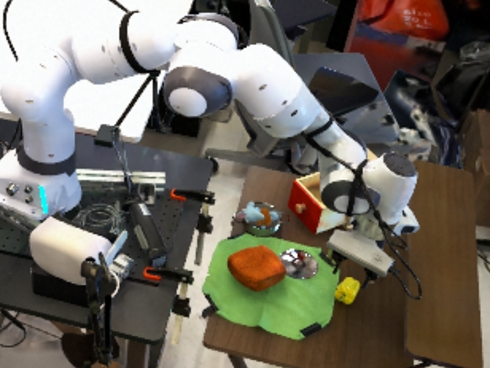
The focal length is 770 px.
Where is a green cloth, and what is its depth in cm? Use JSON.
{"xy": [287, 319], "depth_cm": 172.4}
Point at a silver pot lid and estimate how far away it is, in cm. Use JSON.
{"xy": [303, 262], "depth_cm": 184.2}
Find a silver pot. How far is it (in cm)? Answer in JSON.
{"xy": [272, 227], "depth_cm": 193.3}
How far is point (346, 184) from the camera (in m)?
1.50
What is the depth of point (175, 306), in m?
1.72
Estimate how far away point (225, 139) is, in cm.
328.8
